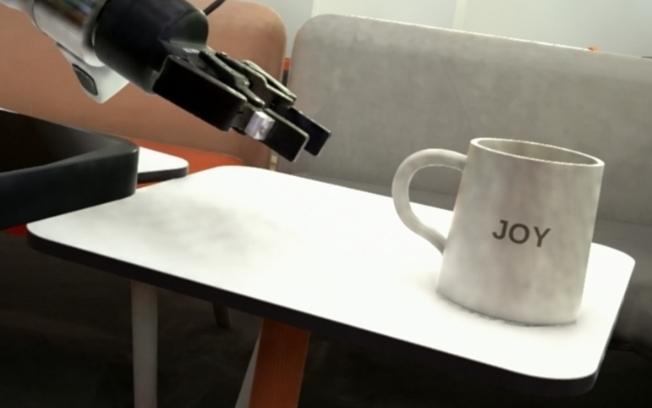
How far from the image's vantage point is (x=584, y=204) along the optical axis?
0.53 metres

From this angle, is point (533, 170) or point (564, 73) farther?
point (564, 73)

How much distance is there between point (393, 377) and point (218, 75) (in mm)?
1466

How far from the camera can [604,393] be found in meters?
2.04

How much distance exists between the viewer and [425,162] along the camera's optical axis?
574 mm

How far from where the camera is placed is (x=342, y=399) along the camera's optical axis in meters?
1.81

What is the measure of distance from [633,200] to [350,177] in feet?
2.01

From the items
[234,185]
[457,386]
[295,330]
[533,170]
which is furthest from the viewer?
[457,386]

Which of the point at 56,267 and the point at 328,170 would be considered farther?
the point at 56,267

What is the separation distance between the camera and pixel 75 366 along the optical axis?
1.79 meters

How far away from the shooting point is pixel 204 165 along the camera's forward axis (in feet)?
5.75

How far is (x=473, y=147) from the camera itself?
551mm

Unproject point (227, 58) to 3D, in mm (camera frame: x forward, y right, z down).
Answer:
(627, -74, -108)

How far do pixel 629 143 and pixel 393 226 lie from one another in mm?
1208

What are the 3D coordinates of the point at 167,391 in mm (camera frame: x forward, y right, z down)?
(1734, -329, 388)

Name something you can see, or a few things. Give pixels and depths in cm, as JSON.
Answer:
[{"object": "white cup", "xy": [534, 190], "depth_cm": 51.9}]

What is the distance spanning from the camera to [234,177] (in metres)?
0.84

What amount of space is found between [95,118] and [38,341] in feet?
1.73
